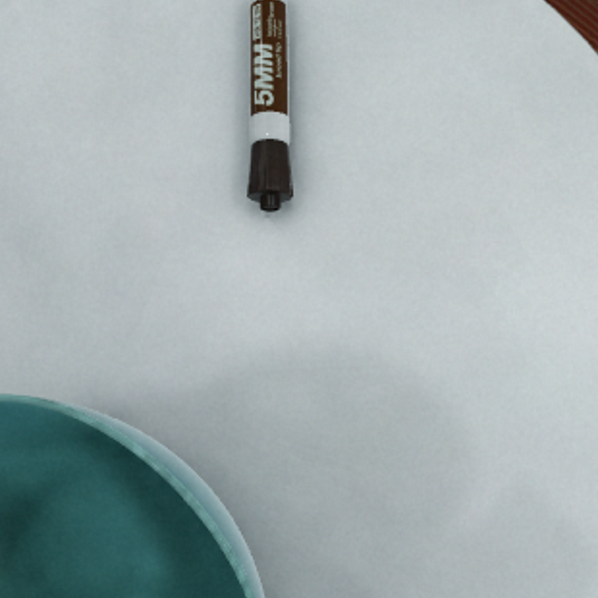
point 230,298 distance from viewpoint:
21.5 cm
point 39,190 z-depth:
22.6 cm
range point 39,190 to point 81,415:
14.7 cm
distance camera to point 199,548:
18.6 cm
